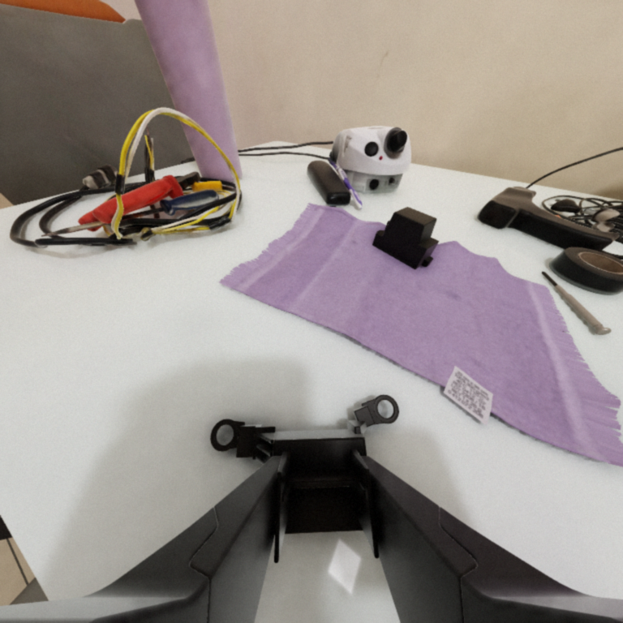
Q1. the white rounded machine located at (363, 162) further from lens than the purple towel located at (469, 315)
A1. Yep.

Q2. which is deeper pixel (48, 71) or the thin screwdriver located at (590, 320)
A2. Pixel (48, 71).

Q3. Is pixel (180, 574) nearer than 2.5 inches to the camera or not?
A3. Yep.

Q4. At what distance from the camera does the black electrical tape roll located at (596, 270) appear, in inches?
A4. 8.0 inches.

